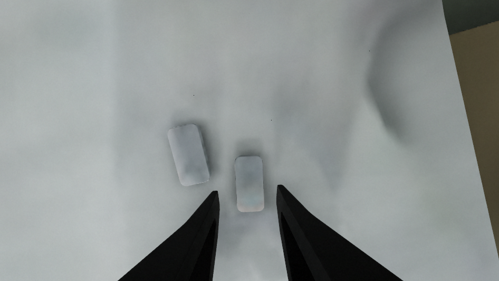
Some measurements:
<question>What move in the gripper's own frame would carry the fingertips to the small grey rectangular block located at 244,175?</question>
<answer>left by 0.002 meters, then up by 0.007 meters, then forward by 0.010 meters</answer>
<question>How much should the end effector move right or left, up or down, and forward or back to get to the spot at 99,29?
a: left by 0.089 meters, then down by 0.086 meters, then forward by 0.055 meters
b: right by 0.089 meters, then up by 0.086 meters, then forward by 0.055 meters
c: left by 0.089 meters, then up by 0.086 meters, then forward by 0.055 meters
d: right by 0.089 meters, then down by 0.086 meters, then forward by 0.055 meters</question>
<answer>c</answer>
<question>how about the spot at 353,6, up or down from the gripper's centerline in the gripper cam?
a: up
b: down</question>
<answer>a</answer>
<question>What is the depth gap between the gripper fingertips and the spot at 353,6, along the approach direction only?
a: 0.057 meters
b: 0.039 meters
c: 0.085 meters</question>
<answer>a</answer>
<question>Figure out whether the spot at 353,6 lies left or right of the hand.
a: right
b: left</question>
<answer>a</answer>
